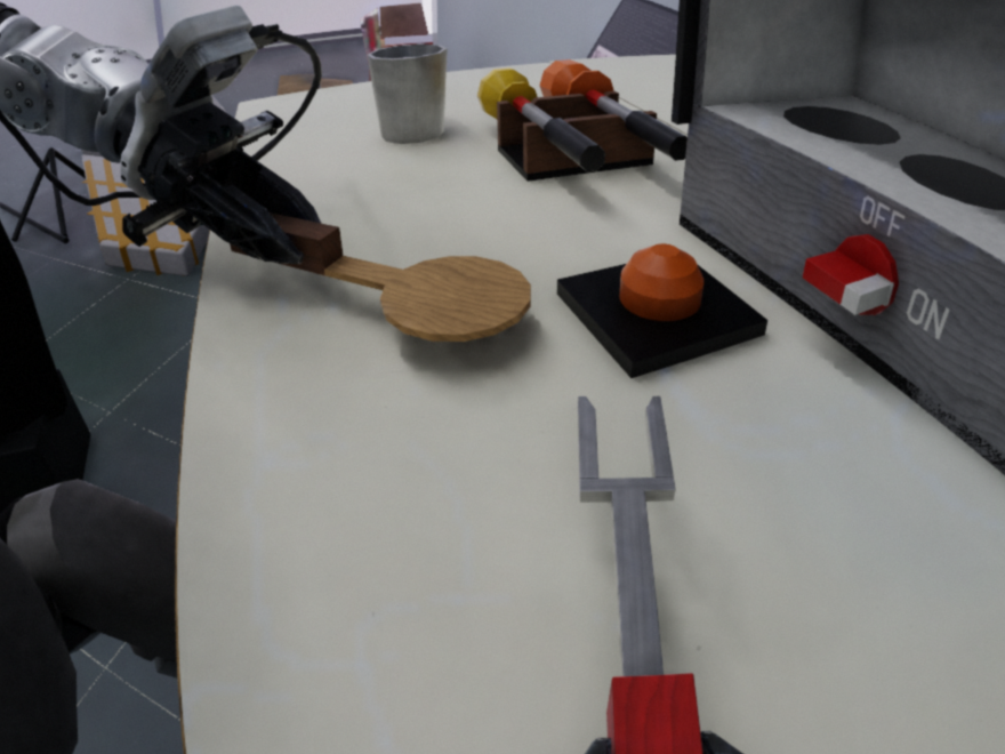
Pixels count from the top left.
Q1. Do you know how wide the gray tapered container at 421,79 is? Reply in plain English.
A1. The estimated width of the gray tapered container at 421,79 is 61 millimetres.

Q2. From this photo, how wide is the orange faceted dome at 666,288? Reply in plain English.
A2. To fit around the orange faceted dome at 666,288, the fingers should spread 39 millimetres.

Q3. Which object has the greater depth, the fork at 646,724 or the gray tapered container at 421,79? Reply in plain English.
A3. From the camera's viewpoint, the farther of the fork at 646,724 and the gray tapered container at 421,79 is the gray tapered container.

